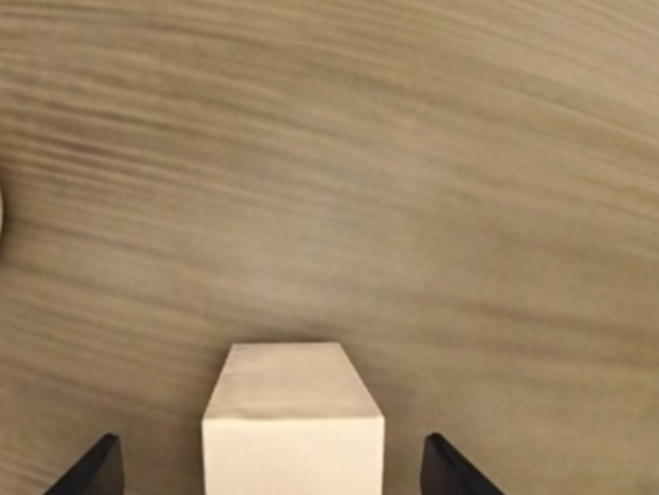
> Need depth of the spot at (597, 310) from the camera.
Approx. 15.2 centimetres.
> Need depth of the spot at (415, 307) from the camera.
Approx. 14.6 centimetres.
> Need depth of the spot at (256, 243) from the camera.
Approx. 14.1 centimetres.
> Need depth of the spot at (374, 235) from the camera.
Approx. 14.4 centimetres.
